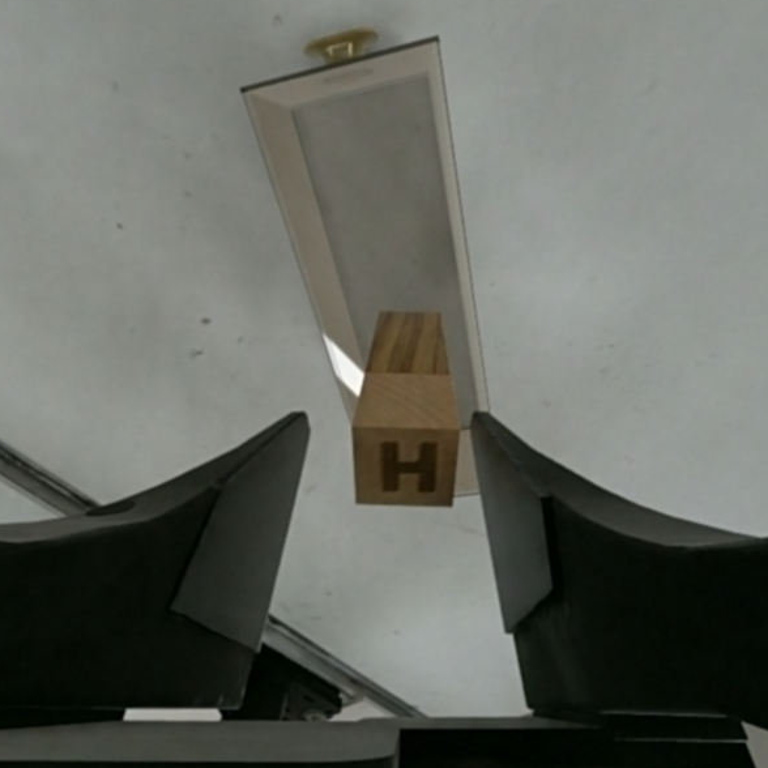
1. How far left or right should I steer the arm to line up with the wood block near (418, 333) (inches)?
right by 0.4 inches
2. How far left or right should I steer the arm to line up with the spot at pixel (665, 72)?
A) right by 5.3 inches
B) left by 5.3 inches
A
3. how far ahead of the gripper tips is the wood block near (418, 333) along its axis
A) 2.5 inches
B) 1.4 inches
B
4. What is the distance between the camera and the spot at pixel (665, 72)?
A) 22.3 inches
B) 7.6 inches
C) 38.3 inches
D) 13.0 inches
B
